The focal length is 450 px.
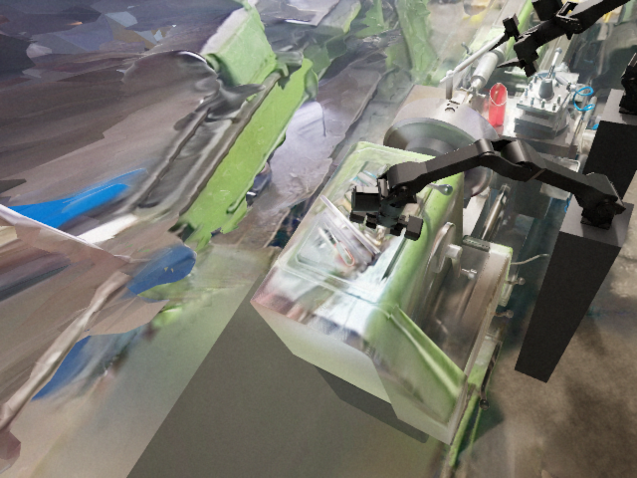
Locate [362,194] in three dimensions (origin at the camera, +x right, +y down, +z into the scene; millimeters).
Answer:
(103, -103, 1042)

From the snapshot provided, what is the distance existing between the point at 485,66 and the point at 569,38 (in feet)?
1.616

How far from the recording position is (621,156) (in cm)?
138.3

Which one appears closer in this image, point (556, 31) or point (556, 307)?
point (556, 31)

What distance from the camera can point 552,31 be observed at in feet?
4.136

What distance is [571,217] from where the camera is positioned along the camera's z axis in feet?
3.841

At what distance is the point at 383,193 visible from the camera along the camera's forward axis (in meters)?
1.027

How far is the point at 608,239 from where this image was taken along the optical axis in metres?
1.114

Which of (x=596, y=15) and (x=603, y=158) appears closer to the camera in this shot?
(x=596, y=15)

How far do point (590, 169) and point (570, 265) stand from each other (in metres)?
0.427

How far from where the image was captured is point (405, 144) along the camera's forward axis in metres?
1.585

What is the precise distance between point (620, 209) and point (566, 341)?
716 mm

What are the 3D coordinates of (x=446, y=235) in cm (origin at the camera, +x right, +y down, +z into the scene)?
(37.6, -1.0, 132.2)

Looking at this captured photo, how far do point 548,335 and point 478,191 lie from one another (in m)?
0.586

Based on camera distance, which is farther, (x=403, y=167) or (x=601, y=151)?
(x=601, y=151)

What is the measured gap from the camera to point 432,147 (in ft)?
4.831

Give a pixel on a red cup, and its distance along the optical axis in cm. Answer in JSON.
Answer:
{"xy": [497, 91], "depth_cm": 174.4}

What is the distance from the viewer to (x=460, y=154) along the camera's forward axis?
95.7 centimetres
